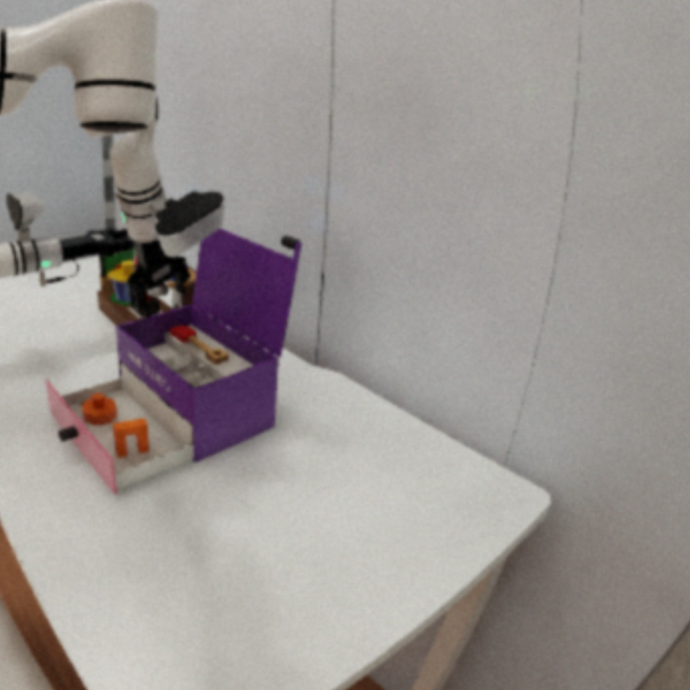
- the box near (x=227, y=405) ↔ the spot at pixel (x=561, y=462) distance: 46 cm
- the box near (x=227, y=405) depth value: 78 cm
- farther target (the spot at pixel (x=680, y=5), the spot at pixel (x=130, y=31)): the spot at pixel (x=680, y=5)
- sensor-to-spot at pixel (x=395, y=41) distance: 75 cm
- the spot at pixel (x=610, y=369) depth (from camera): 69 cm
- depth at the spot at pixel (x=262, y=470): 79 cm
